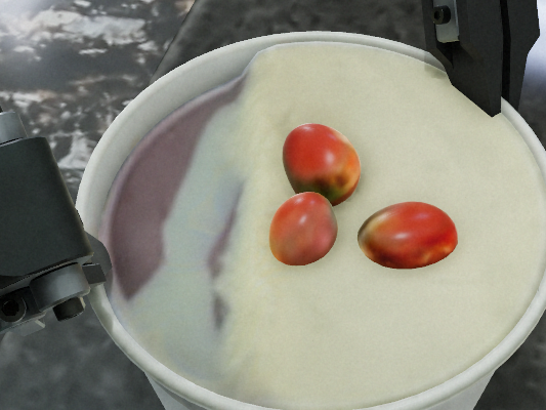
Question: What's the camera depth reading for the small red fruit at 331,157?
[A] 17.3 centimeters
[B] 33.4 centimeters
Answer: [B] 33.4 centimeters

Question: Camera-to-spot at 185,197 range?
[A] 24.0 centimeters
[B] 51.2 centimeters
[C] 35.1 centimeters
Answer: [C] 35.1 centimeters

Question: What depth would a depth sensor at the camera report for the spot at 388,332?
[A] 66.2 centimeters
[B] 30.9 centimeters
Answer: [B] 30.9 centimeters

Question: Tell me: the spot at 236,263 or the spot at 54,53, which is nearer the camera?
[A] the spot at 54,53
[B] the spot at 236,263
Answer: [B] the spot at 236,263

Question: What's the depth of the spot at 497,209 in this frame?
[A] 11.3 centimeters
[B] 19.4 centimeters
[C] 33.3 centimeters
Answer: [C] 33.3 centimeters

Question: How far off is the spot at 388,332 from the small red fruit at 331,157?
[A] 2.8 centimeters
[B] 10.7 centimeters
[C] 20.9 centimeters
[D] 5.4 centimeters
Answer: [D] 5.4 centimeters

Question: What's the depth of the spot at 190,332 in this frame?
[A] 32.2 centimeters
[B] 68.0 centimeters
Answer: [A] 32.2 centimeters

